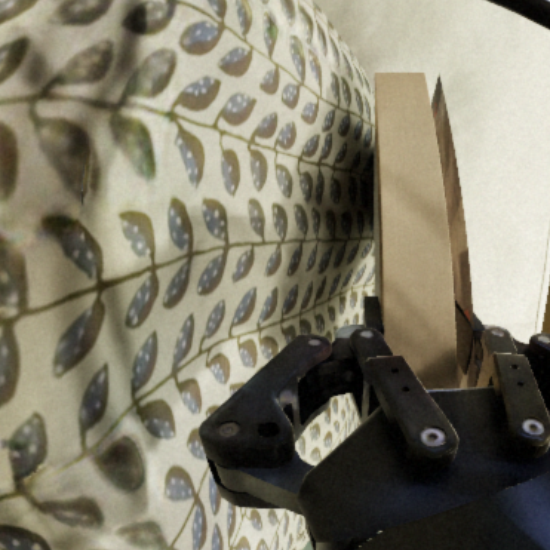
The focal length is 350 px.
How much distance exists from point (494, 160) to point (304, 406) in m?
0.384

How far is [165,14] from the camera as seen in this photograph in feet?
0.268

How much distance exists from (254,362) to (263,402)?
8.2 centimetres

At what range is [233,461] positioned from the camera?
0.074m

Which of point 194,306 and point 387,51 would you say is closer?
point 194,306

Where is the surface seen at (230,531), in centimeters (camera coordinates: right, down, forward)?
(-2.4, 10.8, 12.0)

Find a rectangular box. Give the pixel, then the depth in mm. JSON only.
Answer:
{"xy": [409, 143], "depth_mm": 150}

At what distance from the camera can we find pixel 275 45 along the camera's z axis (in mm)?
132

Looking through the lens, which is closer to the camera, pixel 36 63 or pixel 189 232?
pixel 36 63

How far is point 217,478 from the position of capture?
0.084 metres

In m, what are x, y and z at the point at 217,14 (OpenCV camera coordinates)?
(-0.025, -0.090, 0.097)

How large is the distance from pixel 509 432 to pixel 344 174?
7.07 inches

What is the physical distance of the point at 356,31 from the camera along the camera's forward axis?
0.347 meters

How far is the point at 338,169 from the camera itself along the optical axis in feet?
0.663

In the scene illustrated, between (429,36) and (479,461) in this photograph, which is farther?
(429,36)

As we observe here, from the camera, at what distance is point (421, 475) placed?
0.060 metres

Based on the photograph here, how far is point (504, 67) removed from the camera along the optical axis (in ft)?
1.025

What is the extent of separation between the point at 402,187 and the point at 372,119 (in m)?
0.121
